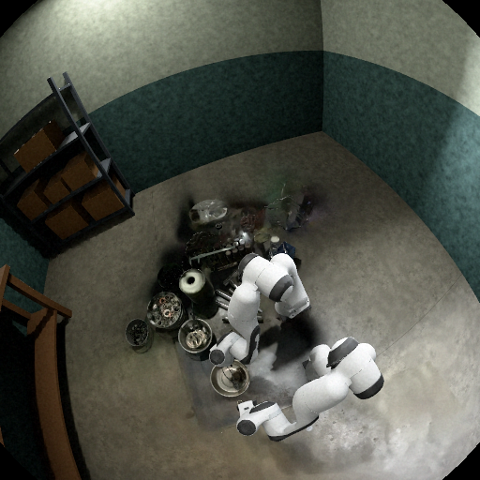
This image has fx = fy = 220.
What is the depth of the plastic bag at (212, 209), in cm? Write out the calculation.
True size ≈ 33.7 cm
Edge pixels: (189, 217), (225, 205)
Size in the image = sqrt((225 - 189)^2 + (217 - 205)^2) = 38 px
Depth = focal length * true size / size in the image = 220 * 33.7 / 38 = 195.1 cm
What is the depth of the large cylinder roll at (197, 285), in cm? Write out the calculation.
True size ≈ 16.4 cm
Edge pixels: (187, 296), (206, 277)
Size in the image = sqrt((206 - 187)^2 + (296 - 277)^2) = 27 px
Depth = focal length * true size / size in the image = 220 * 16.4 / 27 = 133.6 cm
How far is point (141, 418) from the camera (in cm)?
98.0
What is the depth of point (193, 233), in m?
1.794
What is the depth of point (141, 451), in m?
0.828
